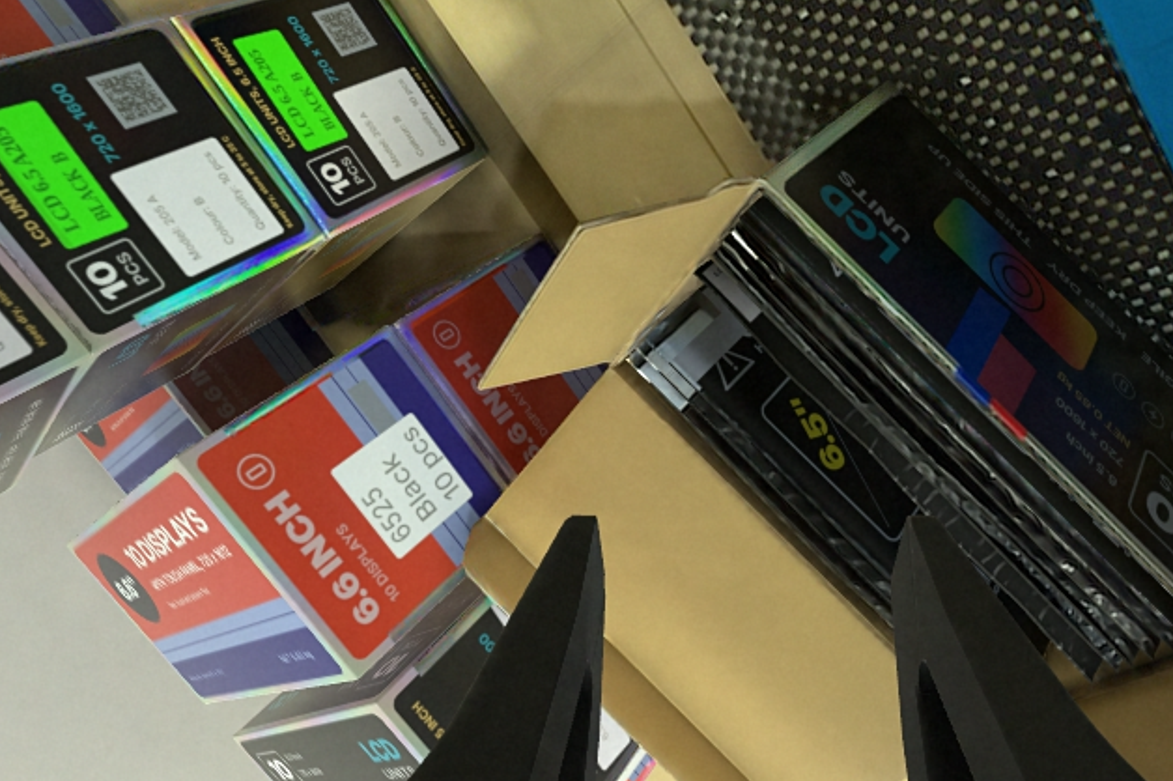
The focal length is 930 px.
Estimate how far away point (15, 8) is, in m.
0.483
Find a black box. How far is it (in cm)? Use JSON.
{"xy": [131, 187], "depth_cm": 31.9}
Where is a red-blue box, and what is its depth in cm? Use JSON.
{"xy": [325, 522], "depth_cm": 33.1}
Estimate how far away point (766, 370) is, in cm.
31.1
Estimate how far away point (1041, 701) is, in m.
0.074
